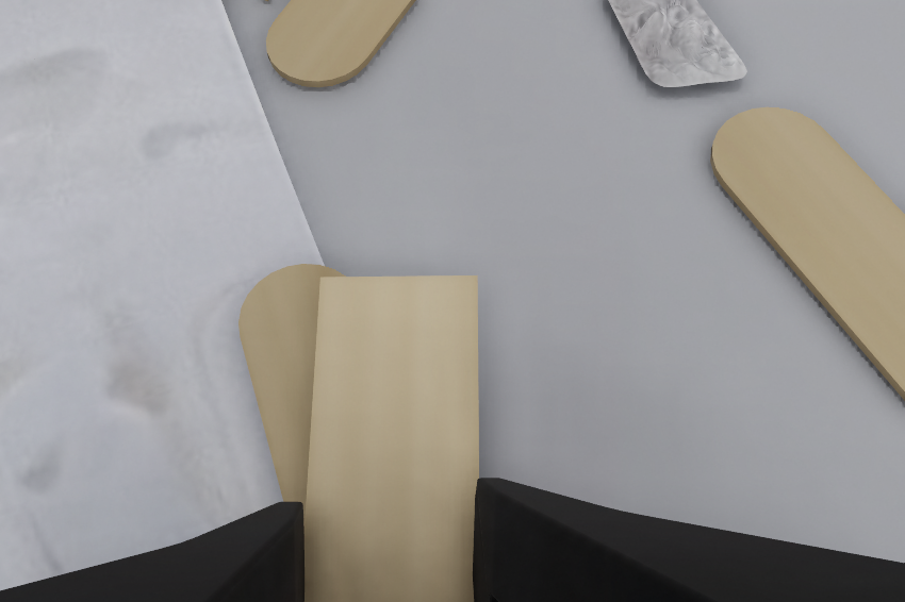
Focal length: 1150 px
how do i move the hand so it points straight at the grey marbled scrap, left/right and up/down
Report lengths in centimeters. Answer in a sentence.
Correction is 5.1 centimeters to the right and 4.5 centimeters up.
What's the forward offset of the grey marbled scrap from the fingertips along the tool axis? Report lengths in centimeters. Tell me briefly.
Still 8.5 centimeters.
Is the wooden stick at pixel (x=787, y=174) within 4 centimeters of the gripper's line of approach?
no
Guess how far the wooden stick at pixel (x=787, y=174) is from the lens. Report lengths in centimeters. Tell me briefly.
About 17.7 centimeters.
